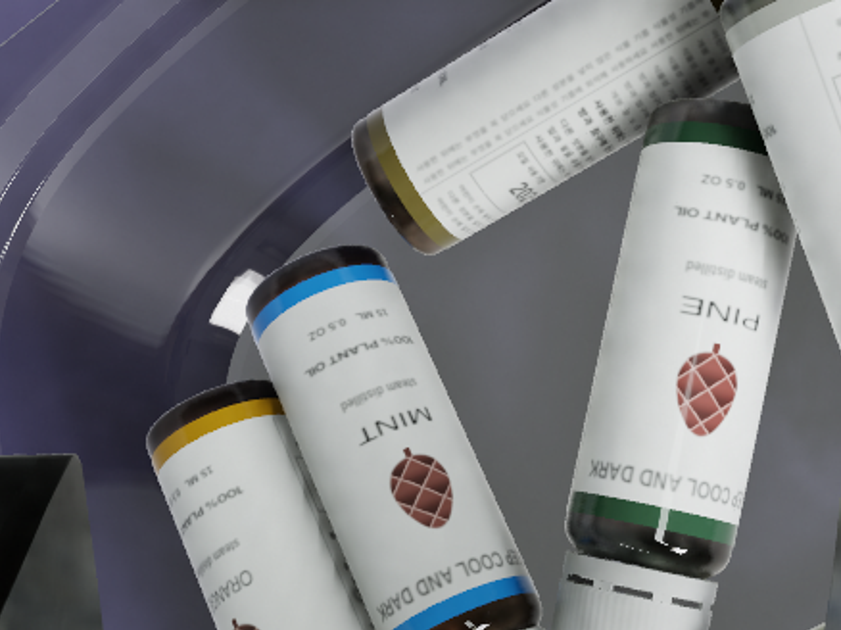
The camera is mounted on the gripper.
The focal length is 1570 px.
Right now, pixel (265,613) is 111 mm from the gripper tips.
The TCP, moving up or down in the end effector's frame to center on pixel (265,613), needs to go 67 mm down.
